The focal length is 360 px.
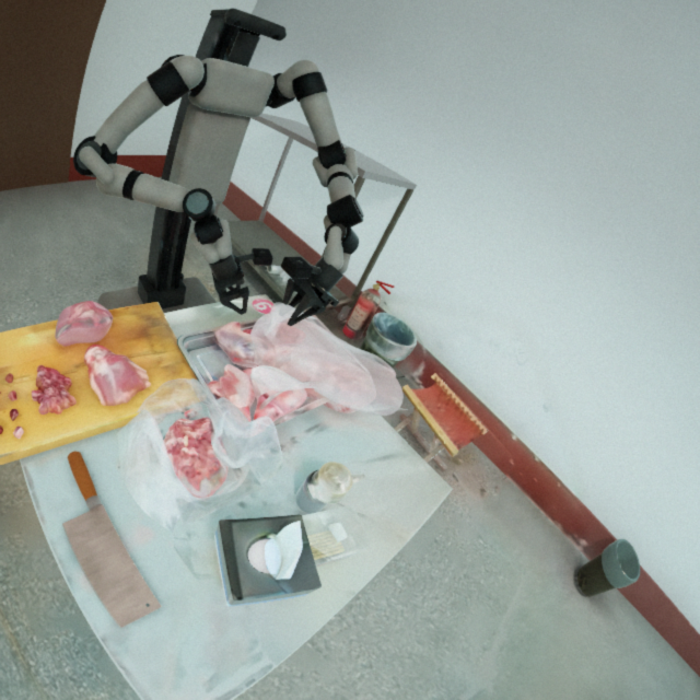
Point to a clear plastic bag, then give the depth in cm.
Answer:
(148, 458), 51.7 cm

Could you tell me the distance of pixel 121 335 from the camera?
2.312 ft

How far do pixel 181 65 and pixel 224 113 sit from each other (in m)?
0.242

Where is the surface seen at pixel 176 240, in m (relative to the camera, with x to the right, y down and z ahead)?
(-0.571, -0.362, 1.043)

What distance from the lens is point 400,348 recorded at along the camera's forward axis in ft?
5.093

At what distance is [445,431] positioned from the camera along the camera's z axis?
1231 millimetres

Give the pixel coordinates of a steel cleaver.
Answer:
(102,563)

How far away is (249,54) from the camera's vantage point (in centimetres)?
65.4

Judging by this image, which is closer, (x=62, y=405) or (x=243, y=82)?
(x=62, y=405)

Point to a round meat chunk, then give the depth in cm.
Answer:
[74, 319], 60.6 cm

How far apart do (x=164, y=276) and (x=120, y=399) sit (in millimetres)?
679

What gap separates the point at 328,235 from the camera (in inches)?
26.11

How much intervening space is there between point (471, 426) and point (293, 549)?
104.7cm

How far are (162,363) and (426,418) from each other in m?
0.881

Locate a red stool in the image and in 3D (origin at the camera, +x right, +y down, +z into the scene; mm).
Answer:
(442,416), at (349, 250, 1303)

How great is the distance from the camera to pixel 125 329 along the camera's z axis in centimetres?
72.0

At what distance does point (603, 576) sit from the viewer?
109.7 centimetres

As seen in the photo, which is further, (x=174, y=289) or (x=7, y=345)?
(x=174, y=289)

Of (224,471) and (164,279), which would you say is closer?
(224,471)

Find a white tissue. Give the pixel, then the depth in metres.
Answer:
(282, 558), 0.416 metres

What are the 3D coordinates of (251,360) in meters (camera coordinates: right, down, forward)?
(-0.231, 0.024, 0.812)

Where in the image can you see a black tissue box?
(232, 560)

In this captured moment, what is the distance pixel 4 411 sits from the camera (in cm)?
43.7
